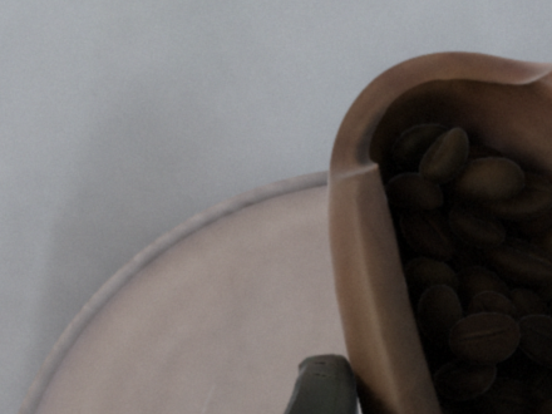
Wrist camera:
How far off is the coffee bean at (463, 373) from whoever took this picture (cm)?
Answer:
~11.7cm
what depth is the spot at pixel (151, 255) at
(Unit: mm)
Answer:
~158mm
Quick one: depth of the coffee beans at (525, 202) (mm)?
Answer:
~126mm
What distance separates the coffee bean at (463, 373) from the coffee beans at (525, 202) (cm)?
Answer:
~2.8cm
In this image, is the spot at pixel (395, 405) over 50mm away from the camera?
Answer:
yes
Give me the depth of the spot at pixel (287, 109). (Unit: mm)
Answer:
~231mm
